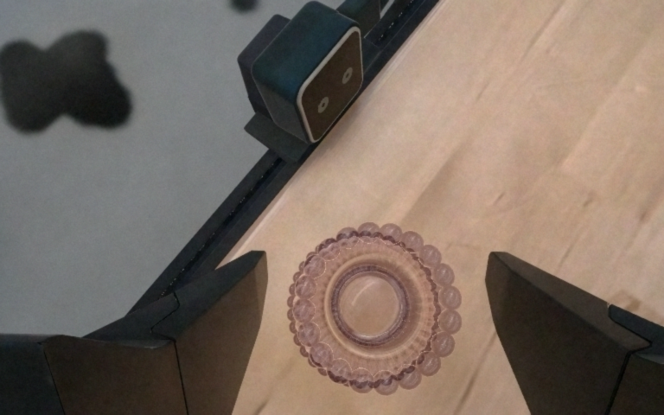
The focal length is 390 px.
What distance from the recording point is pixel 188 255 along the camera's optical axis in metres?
0.190

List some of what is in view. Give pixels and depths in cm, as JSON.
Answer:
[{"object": "pink glass candlestick holder", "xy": [379, 328], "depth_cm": 11.3}]

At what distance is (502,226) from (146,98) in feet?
3.866

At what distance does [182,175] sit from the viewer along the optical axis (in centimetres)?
107.3

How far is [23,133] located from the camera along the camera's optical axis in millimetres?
1122

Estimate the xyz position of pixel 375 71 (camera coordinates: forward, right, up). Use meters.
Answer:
(0.211, 0.023, 0.073)

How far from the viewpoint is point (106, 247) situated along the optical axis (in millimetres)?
1029

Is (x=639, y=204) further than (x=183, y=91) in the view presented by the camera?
No

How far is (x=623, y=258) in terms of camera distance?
0.182 m

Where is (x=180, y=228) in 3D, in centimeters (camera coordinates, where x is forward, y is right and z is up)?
(103.5, -40.0, -5.6)

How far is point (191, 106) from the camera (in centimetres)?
112.6

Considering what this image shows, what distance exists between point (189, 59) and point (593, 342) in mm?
1281

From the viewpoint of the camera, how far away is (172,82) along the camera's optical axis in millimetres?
1148

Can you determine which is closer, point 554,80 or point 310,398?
point 310,398

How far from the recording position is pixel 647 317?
0.175 metres

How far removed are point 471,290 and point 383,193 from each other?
0.061 meters

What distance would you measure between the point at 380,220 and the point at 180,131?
1045 mm

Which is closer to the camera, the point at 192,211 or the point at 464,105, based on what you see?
the point at 464,105
